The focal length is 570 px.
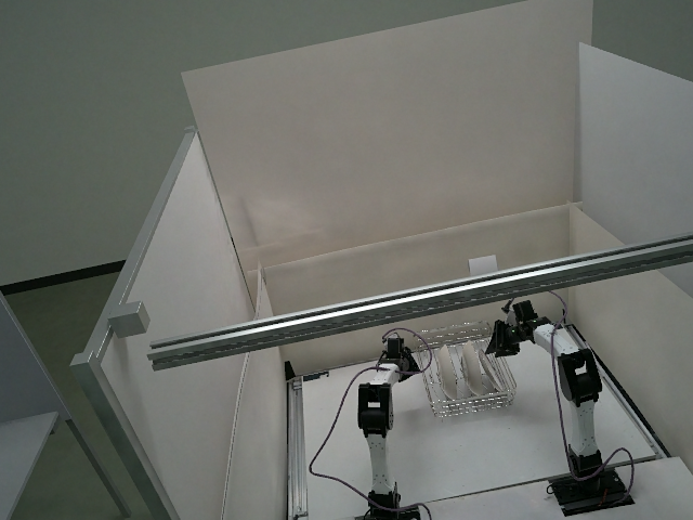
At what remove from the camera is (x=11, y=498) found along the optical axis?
2108 mm

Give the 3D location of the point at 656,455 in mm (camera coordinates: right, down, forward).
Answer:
(978, 617, 1803)

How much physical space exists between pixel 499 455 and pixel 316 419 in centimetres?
68.0

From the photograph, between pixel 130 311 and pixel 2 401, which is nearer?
pixel 130 311

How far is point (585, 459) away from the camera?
163.9 centimetres

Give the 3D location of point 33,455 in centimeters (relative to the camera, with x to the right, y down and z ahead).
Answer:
(-124.8, 77.9, 228.2)

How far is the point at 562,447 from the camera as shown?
6.105ft

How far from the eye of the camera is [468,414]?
2053mm

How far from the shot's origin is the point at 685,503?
1627 mm

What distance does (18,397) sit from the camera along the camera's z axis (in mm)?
2433

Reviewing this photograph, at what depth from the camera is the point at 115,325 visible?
995 millimetres

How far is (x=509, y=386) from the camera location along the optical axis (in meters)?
2.132

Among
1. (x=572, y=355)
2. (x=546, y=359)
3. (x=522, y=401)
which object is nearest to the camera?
(x=572, y=355)

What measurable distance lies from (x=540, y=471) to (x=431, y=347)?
2.434 ft

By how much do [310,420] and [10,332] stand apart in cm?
124.2

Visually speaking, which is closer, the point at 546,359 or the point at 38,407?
the point at 546,359

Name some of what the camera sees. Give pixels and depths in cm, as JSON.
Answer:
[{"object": "plate", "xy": [468, 364], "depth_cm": 201.6}]

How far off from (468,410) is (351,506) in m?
0.531
